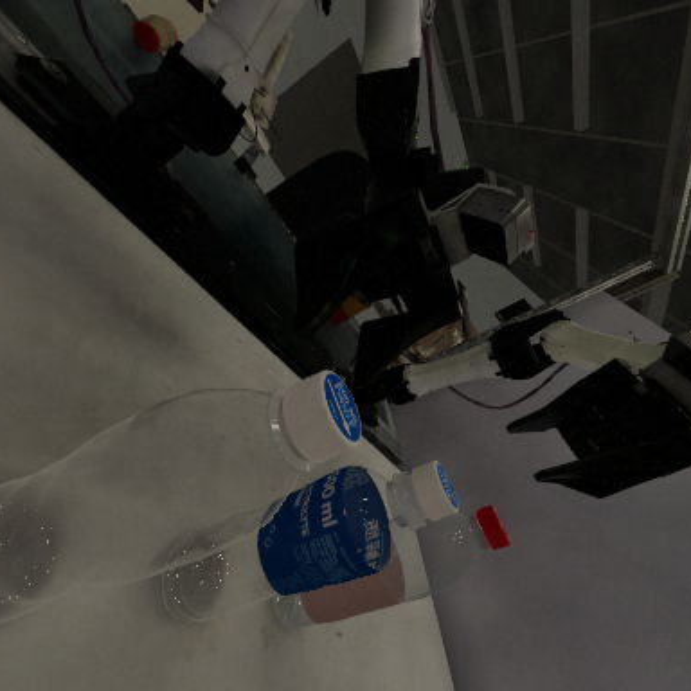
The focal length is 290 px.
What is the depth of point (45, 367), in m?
0.210
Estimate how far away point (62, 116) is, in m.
0.318
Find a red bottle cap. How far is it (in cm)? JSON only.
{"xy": [493, 526], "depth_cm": 24.1}
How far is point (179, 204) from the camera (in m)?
0.415
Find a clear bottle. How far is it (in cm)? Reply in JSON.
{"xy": [197, 441], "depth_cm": 9.2}
